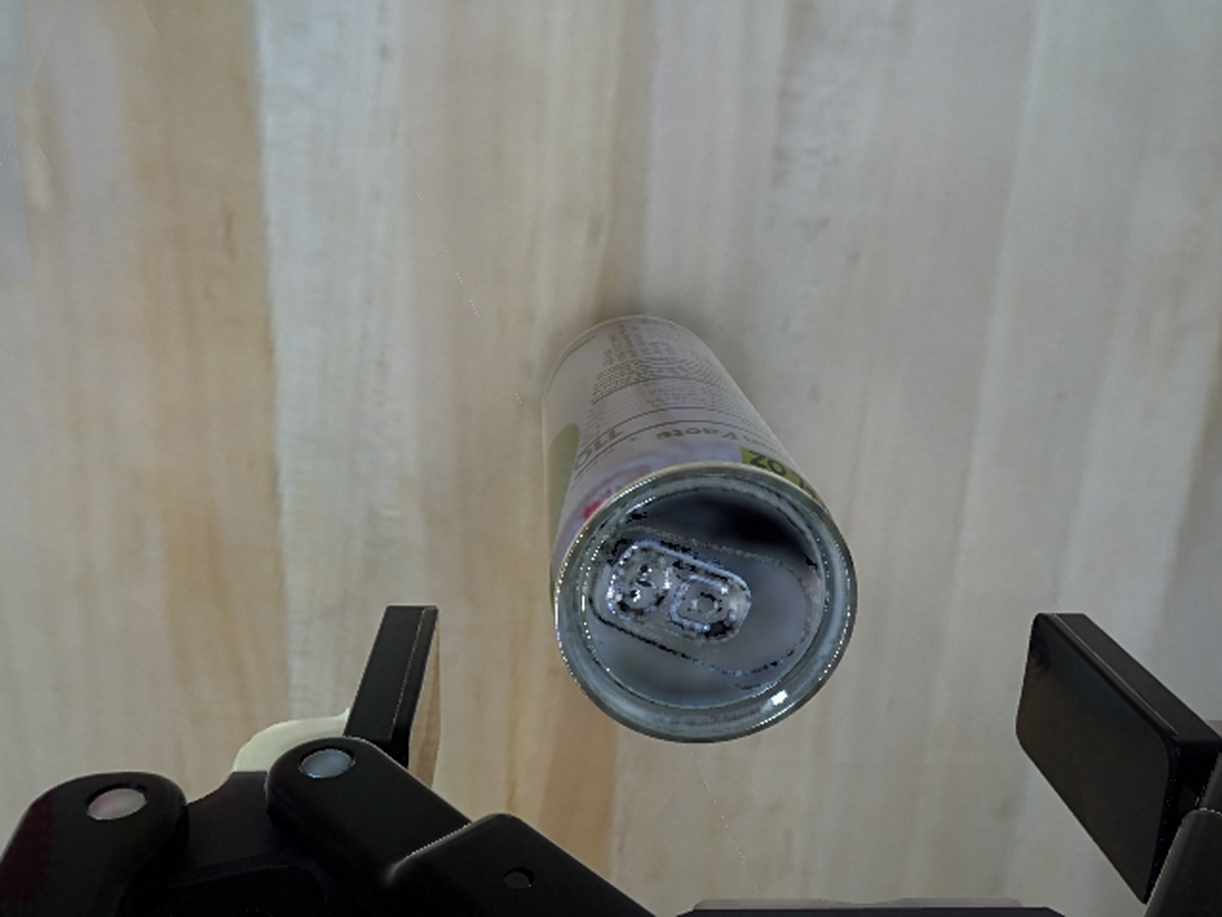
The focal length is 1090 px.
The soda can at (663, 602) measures 5.1 centimetres across.
